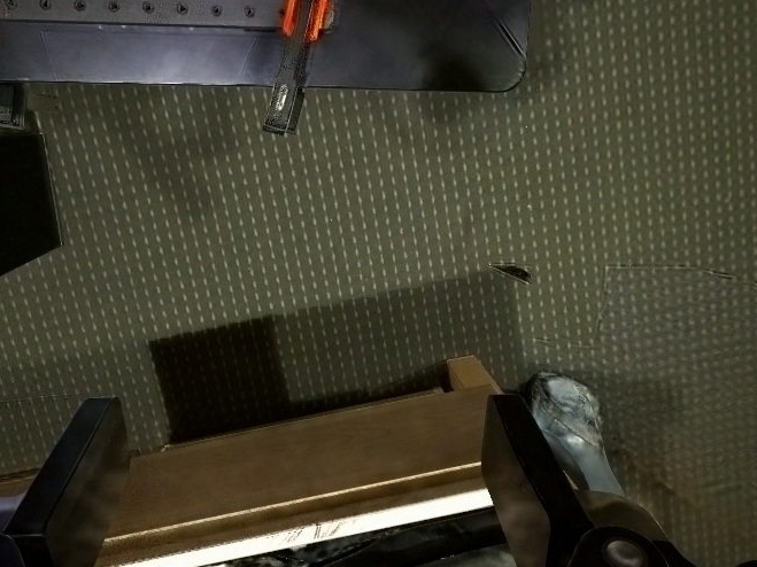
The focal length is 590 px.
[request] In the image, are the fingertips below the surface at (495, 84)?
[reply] yes
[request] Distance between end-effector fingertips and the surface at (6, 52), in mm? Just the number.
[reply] 440
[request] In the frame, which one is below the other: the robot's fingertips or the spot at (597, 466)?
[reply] the spot at (597, 466)
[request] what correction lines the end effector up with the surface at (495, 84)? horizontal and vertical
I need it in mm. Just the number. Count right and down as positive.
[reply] [150, -29]
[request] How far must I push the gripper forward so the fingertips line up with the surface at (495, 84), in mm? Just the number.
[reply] 377
